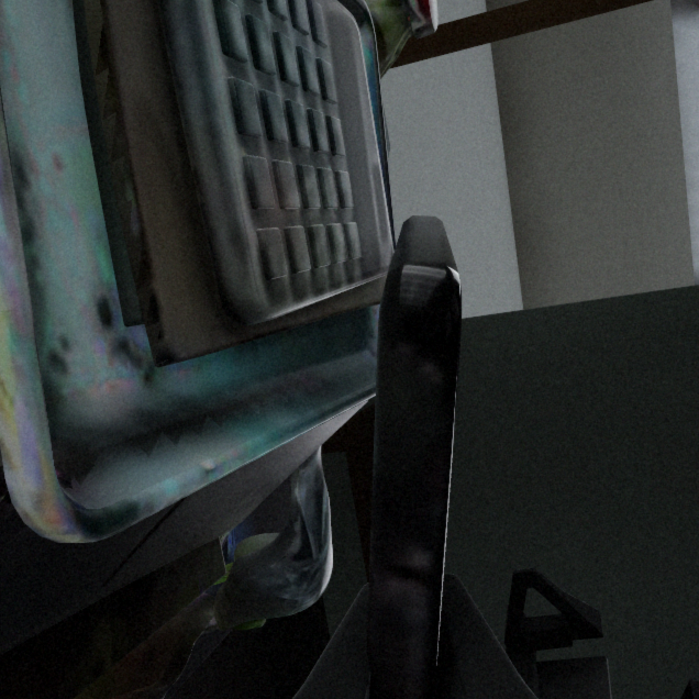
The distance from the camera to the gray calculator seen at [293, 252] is 20.7 centimeters.
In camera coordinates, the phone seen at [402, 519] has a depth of 6.8 centimeters.
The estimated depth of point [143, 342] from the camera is 18.1 centimeters.
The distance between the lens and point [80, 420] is 15.7 centimeters.
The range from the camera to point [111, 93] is 16.3 centimeters.
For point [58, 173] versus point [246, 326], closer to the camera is point [58, 173].
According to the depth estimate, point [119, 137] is 16.4 centimeters from the camera.
